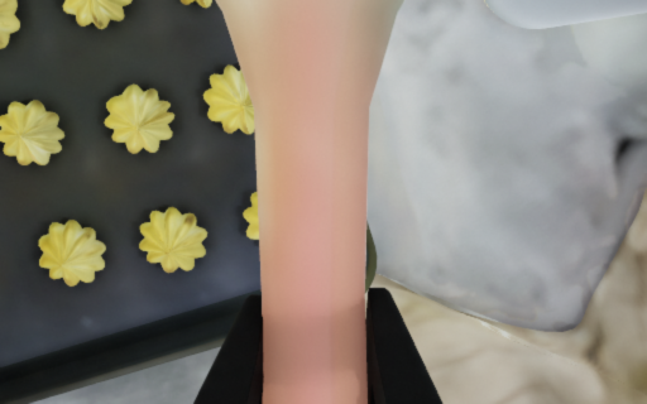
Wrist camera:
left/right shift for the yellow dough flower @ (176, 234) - Left by 73 mm.
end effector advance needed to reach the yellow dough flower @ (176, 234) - 164 mm.
